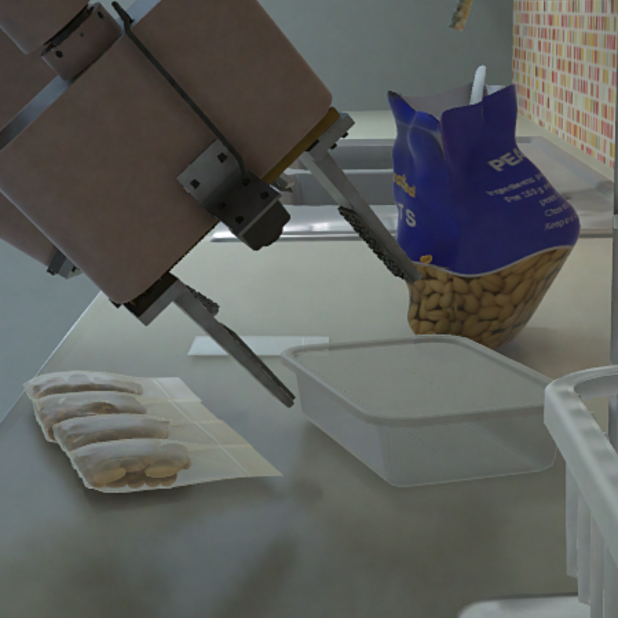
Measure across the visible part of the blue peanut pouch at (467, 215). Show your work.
Actual size ~ 11.9 cm
Endpoints: (396, 225), (570, 203)
Apparent size = sqrt((570 - 396)**2 + (225 - 203)**2) = 175 px
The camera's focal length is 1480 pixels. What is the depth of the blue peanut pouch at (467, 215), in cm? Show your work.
Distance from the camera = focal length * actual size / apparent size = 1480 * 11.9 / 175 = 100.6 cm
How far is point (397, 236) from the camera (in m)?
1.036
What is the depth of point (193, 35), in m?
0.679
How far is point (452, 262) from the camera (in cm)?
99.4
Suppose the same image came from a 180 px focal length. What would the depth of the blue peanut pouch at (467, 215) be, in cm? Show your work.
Distance from the camera = focal length * actual size / apparent size = 180 * 11.9 / 175 = 12.2 cm
